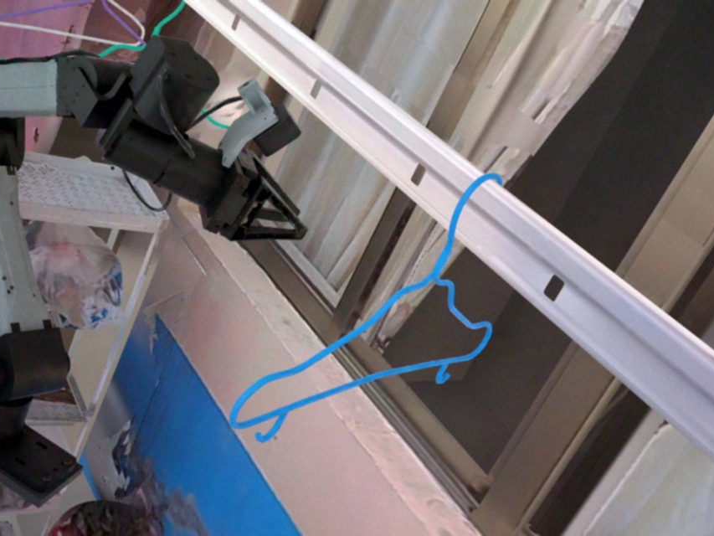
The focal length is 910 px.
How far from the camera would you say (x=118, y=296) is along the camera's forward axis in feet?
5.921

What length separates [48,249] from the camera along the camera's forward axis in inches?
69.63

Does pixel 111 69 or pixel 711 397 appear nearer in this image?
pixel 711 397

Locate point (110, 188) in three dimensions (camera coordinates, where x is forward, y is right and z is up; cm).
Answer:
(187.7, -51.0, 16.6)

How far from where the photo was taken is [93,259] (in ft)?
5.922

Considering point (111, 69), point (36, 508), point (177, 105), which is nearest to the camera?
point (177, 105)

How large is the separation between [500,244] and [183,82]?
0.307 meters

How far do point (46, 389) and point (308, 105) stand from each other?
0.423 metres

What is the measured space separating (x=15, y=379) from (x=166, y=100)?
0.363m

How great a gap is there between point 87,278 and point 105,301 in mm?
57

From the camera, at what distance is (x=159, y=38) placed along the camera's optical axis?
803mm

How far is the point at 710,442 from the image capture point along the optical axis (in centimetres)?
64.5

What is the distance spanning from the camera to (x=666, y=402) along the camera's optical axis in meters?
0.670

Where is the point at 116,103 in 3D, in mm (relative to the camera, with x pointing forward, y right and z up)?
(845, -224, 153)

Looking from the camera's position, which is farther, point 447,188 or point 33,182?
point 33,182

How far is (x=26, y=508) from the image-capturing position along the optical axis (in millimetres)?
1996

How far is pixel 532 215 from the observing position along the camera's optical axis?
76.0 centimetres

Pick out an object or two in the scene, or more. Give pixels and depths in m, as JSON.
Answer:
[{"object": "purple plastic hanger", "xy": [79, 3], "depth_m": 1.368}, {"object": "white hanger rail", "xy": [618, 322], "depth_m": 0.702}, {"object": "blue plastic hanger", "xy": [377, 316], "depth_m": 0.793}]
